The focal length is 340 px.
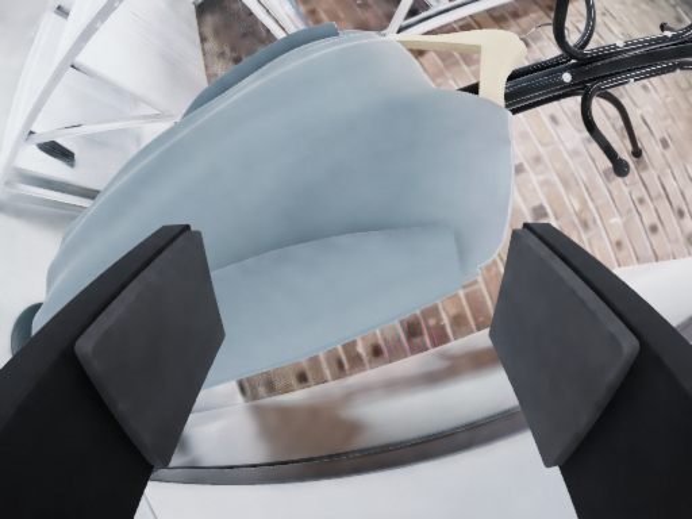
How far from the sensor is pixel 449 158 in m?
0.19

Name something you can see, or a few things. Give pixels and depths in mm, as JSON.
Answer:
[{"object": "hanging blue-grey garment", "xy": [360, 161], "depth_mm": 206}, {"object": "black coat rack", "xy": [629, 66], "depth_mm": 230}]

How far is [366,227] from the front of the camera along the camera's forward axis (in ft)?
0.59

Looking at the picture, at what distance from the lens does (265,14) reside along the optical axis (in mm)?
602

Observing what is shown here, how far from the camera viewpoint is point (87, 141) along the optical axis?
3.101 feet

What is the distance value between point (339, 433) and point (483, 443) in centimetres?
19.9

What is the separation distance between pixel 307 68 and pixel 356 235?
7.65 inches

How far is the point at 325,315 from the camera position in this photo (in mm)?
157

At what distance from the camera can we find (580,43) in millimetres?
280

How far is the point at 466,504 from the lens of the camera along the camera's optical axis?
18.8cm

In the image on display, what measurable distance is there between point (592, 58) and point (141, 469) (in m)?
0.47

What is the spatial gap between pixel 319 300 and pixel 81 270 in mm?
368

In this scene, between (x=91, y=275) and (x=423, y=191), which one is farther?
(x=91, y=275)

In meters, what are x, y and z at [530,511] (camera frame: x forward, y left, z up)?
(0.170, -0.135, -0.184)

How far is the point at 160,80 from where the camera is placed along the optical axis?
2.592 ft

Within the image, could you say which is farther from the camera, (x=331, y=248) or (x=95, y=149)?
(x=95, y=149)

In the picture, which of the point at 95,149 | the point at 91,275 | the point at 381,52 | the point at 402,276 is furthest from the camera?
the point at 95,149

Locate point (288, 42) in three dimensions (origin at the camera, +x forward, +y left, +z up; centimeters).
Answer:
(40.1, 8.1, 30.6)
